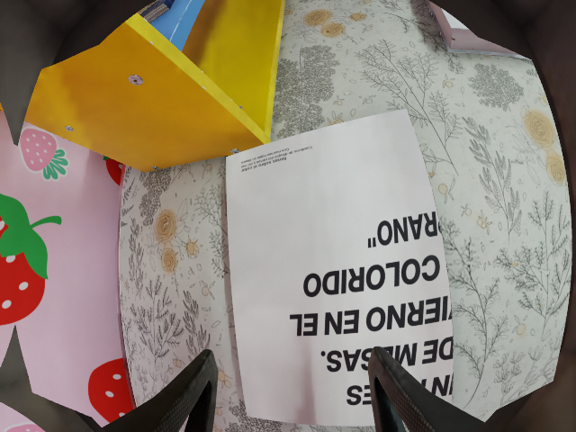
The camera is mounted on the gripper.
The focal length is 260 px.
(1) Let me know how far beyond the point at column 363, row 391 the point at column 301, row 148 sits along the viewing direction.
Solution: It's 0.052 meters deeper.
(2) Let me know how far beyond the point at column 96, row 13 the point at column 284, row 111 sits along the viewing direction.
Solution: It's 0.238 meters deeper.
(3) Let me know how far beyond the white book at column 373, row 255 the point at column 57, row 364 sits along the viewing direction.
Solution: It's 0.048 meters deeper.
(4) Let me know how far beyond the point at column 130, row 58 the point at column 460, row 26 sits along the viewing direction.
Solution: It's 0.041 meters deeper.
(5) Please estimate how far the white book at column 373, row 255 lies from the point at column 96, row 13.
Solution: About 0.163 meters apart.
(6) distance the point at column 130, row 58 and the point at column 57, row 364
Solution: 0.371 meters
